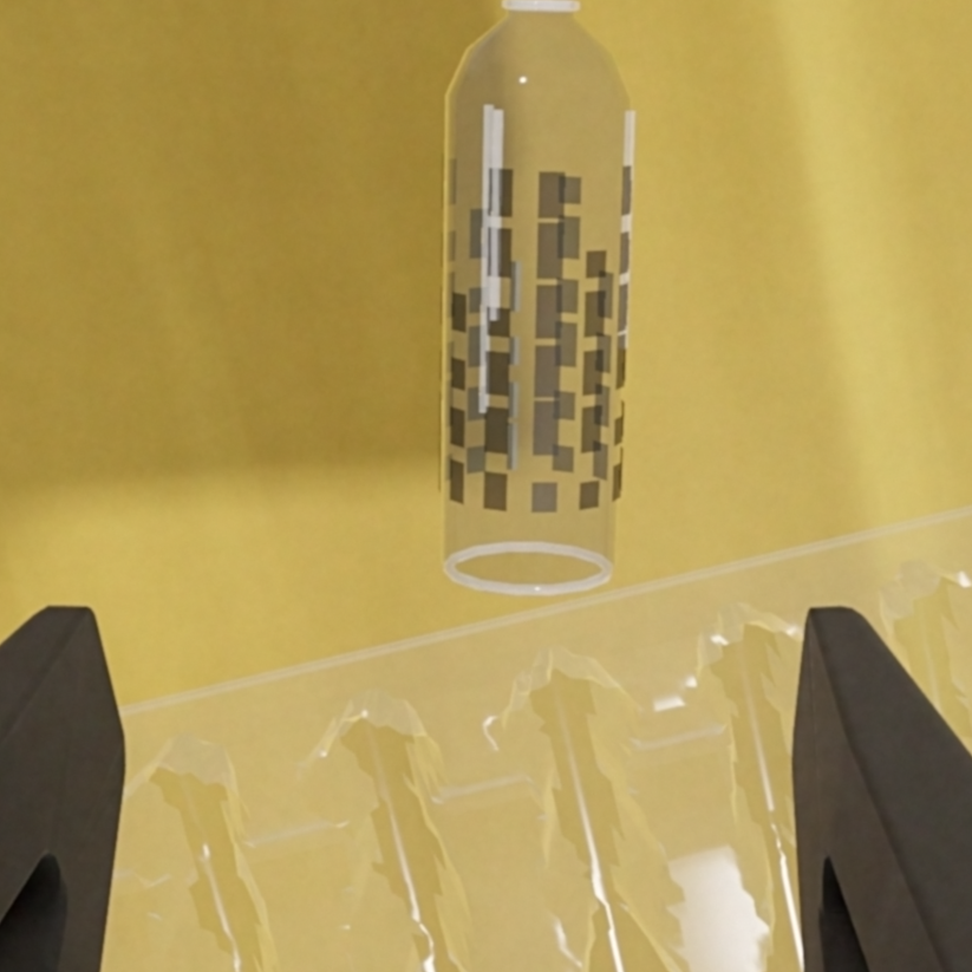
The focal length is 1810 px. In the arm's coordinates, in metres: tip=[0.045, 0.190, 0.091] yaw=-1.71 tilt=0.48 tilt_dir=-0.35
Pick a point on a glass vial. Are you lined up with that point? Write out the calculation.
Glass vial: pixel (553, 483)
Spot straight below the gripper: (429, 454)
Offset right in the image ≈ 0.011 m
Offset up in the image ≈ 0.001 m
Image right, in the arm's axes = (cos(yaw), sin(yaw)) = (cos(-1.71), sin(-1.71)) = (-0.139, -0.990)
Image up, in the arm's axes = (-sin(yaw), cos(yaw)) = (0.990, -0.139)
Move = offset right × image right + offset up × image up = 0.011 × (-0.139, -0.990) + 0.001 × (0.990, -0.139) = (-0.001, -0.011) m
Goal = tip + move = (0.045, 0.190) + (-0.001, -0.011) = (0.044, 0.179) m
Distance to move = √((-0.001)² + (-0.011)²) = 0.011 m
Lined up (within 0.02 m)? 0.011 < 0.02, so yes
